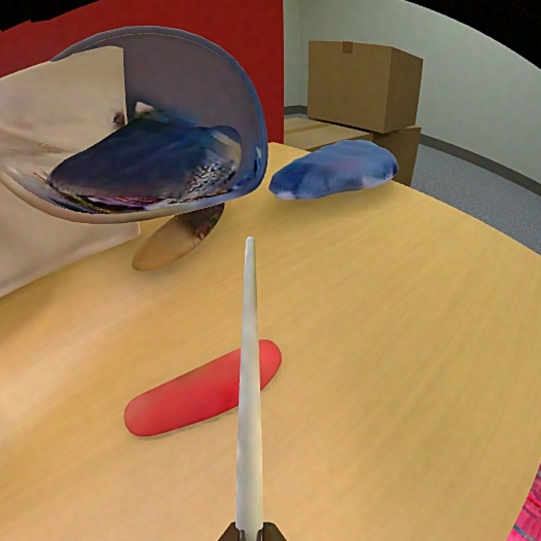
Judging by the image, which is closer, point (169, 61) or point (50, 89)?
point (50, 89)

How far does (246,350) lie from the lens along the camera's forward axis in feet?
0.361

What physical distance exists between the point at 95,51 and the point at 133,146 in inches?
3.79

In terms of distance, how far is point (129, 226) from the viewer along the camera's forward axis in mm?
318

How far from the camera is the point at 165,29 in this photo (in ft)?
0.735

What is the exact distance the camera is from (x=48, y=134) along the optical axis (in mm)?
214

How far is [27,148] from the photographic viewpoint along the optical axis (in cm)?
20.7

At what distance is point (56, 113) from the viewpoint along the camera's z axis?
0.209 metres

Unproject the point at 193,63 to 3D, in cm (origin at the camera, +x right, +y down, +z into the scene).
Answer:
(-7.2, -21.1, 27.3)

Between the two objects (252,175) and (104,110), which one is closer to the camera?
(104,110)

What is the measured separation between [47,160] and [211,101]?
0.176 metres

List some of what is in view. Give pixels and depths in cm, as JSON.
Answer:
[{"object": "blue cloth", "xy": [294, 183], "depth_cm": 33.9}]

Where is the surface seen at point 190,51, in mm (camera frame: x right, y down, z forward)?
(-73, -217, 261)

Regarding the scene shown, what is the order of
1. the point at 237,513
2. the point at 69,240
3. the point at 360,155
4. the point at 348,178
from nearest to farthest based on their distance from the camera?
the point at 237,513 < the point at 69,240 < the point at 348,178 < the point at 360,155

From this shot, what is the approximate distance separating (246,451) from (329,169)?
0.337 metres

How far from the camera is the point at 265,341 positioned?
214 mm

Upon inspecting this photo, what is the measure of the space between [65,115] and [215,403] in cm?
26.0

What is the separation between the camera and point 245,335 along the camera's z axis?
0.116 m
